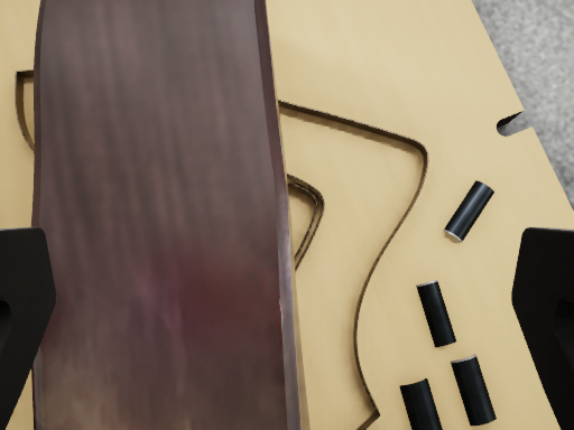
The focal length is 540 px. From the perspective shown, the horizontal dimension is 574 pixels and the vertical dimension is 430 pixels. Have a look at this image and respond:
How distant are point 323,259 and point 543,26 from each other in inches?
5.74

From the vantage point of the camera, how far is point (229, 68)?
0.463 ft

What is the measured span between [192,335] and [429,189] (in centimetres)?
12.0

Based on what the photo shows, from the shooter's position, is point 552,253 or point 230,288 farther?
point 230,288

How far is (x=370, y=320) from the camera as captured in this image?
0.208 meters

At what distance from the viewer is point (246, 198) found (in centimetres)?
13.7

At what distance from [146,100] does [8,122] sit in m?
0.112

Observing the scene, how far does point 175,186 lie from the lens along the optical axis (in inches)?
5.46

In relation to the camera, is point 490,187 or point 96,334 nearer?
point 96,334

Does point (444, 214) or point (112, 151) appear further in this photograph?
point (444, 214)

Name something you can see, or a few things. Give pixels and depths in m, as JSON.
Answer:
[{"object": "small black half-cylinder", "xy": [440, 329], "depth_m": 0.204}]

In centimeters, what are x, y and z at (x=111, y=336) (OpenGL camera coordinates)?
(-4.3, -3.0, -13.4)

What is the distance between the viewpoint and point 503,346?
20.5 cm

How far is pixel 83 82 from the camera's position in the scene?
14.1cm

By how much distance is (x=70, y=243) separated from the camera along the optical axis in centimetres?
13.7

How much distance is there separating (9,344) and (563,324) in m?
0.081

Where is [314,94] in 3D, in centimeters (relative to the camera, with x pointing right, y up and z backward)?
(1.1, 4.9, -22.1)

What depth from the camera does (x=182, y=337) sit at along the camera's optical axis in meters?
0.133
